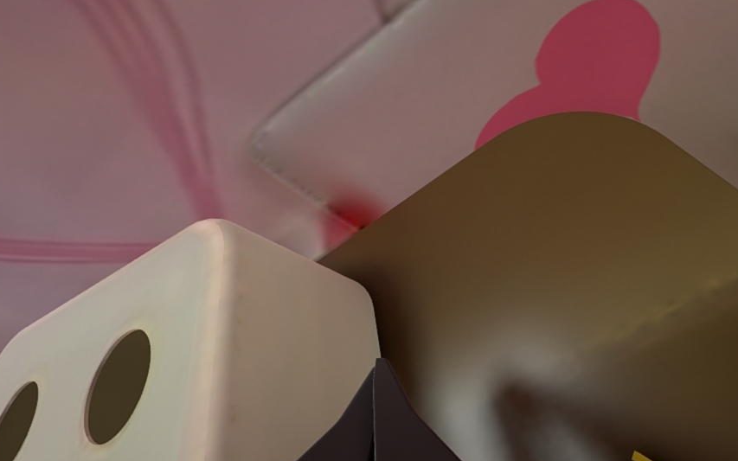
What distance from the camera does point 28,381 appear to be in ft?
0.528

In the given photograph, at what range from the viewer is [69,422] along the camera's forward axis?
13.0 centimetres

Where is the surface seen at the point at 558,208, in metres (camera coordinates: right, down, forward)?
(0.080, -0.009, 0.152)

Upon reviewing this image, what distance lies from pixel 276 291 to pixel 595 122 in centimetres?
15.0

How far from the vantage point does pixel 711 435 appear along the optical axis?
0.103 metres

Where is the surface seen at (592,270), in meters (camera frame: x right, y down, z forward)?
(0.084, 0.015, 0.136)

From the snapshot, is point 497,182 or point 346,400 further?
point 497,182

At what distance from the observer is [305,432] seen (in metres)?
0.118

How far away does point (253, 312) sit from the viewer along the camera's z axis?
12.1 cm

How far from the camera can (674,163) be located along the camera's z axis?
0.134m

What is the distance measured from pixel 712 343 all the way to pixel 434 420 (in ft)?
0.318

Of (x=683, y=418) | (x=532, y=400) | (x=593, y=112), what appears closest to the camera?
(x=683, y=418)

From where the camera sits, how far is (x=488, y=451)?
0.439 ft

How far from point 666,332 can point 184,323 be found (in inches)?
5.95

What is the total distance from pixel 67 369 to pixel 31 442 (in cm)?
2.4

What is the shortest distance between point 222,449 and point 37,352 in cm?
12.6

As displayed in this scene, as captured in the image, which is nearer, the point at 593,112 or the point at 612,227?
the point at 612,227

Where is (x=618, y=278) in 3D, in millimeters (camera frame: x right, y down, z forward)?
(90, 17, 130)

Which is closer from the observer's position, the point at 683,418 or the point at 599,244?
the point at 683,418

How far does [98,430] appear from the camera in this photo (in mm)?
218

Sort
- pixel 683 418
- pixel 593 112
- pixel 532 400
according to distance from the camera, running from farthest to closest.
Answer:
pixel 593 112 > pixel 532 400 > pixel 683 418

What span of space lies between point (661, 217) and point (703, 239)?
1.4 centimetres

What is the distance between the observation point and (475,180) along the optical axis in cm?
18.1
